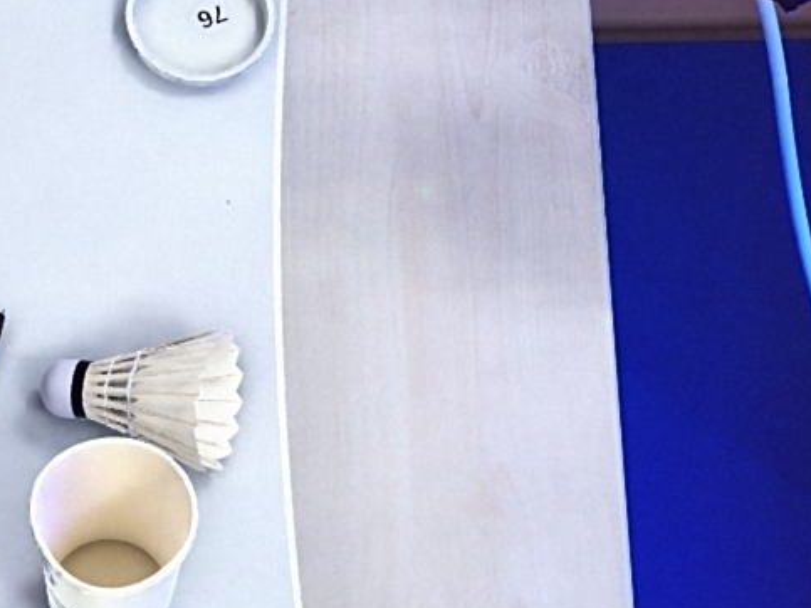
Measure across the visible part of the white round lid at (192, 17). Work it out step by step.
Real size: about 6.7 cm
Edges: (126, 17), (274, 17)
Size in pixels = 274 - 126 = 148 px
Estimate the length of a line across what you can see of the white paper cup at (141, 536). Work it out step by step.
Real size: about 6.7 cm
Edges: (42, 561), (196, 524)
Size in pixels = sqrt((196 - 42)^2 + (561 - 524)^2) = 158 px
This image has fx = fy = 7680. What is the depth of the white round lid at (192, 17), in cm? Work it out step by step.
Distance = focal length * real size / size in pixels = 7680 * 6.7 / 148 = 347.7 cm
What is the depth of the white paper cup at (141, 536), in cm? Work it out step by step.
Distance = focal length * real size / size in pixels = 7680 * 6.7 / 158 = 325.7 cm
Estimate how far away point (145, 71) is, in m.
3.444
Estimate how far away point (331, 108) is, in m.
3.498
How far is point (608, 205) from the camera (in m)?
4.314
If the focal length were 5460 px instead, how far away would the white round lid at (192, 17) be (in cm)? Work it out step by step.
Distance = focal length * real size / size in pixels = 5460 * 6.7 / 148 = 247.2 cm
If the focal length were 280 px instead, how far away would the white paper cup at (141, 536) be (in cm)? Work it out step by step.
Distance = focal length * real size / size in pixels = 280 * 6.7 / 158 = 11.9 cm
